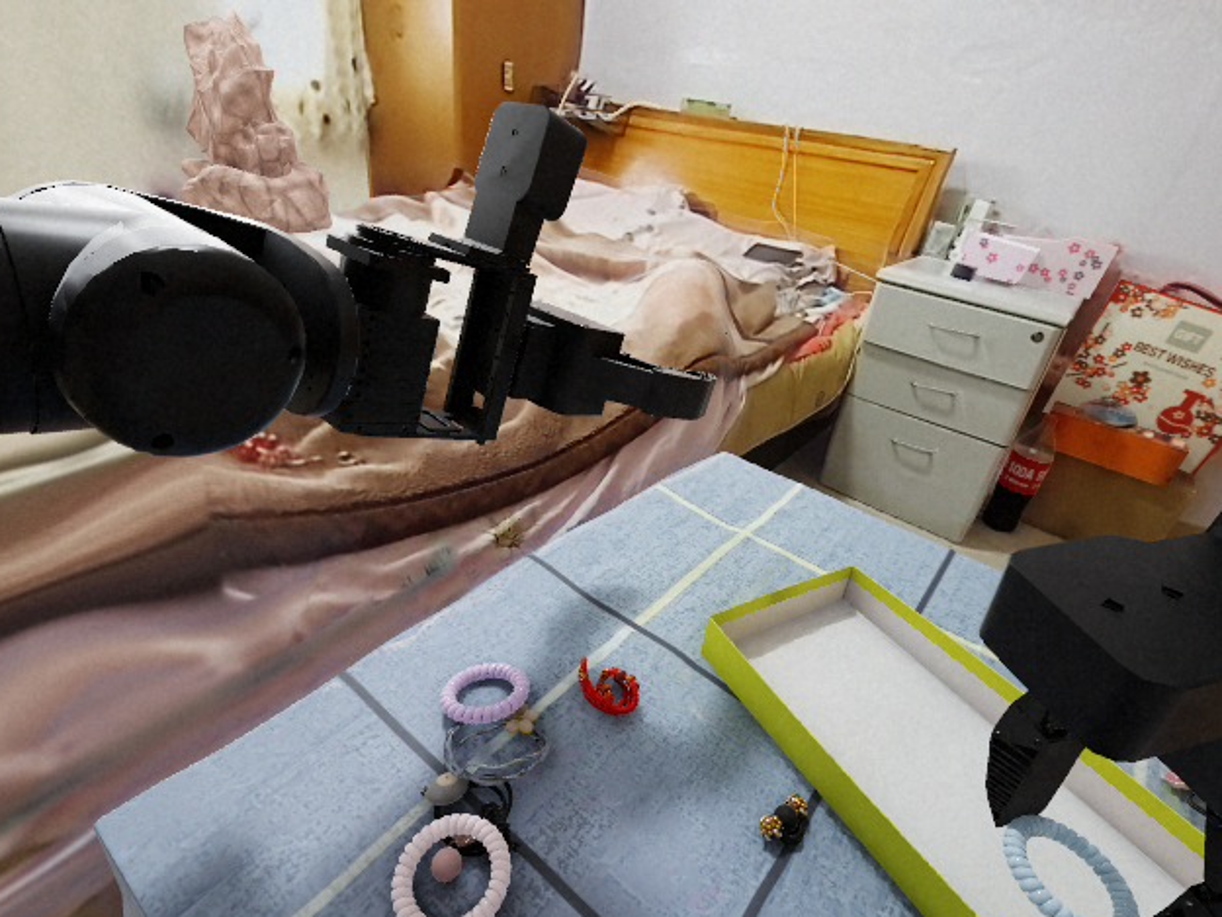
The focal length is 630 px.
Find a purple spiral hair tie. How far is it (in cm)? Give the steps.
Position in the image: (456, 681)
Opposite edges: (442, 693), (527, 693)
Size in the image = 527 - 442 = 85 px
True size ≈ 5.2 cm
Depth = focal length * true size / size in the image = 630 * 5.2 / 85 = 38.5 cm
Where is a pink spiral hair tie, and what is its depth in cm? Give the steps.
Position in the image: (499, 865)
Opposite edges: (395, 875), (509, 875)
Size in the image = 509 - 395 = 114 px
True size ≈ 5.3 cm
Depth = focal length * true size / size in the image = 630 * 5.3 / 114 = 29.3 cm
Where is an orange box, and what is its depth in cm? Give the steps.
Position in the image: (1086, 423)
Opposite edges: (1106, 468), (1128, 407)
Size in the image = sqrt((1128 - 1106)^2 + (468 - 407)^2) = 65 px
True size ≈ 15.4 cm
Depth = focal length * true size / size in the image = 630 * 15.4 / 65 = 149.3 cm
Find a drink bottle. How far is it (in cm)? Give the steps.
Position in the image: (1029, 448)
Opposite edges: (995, 529), (1052, 414)
Size in the image = sqrt((1052 - 995)^2 + (529 - 414)^2) = 128 px
True size ≈ 32.9 cm
Depth = focal length * true size / size in the image = 630 * 32.9 / 128 = 161.9 cm
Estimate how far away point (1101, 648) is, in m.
0.143
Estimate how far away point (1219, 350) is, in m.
1.424
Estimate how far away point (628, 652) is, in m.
0.449
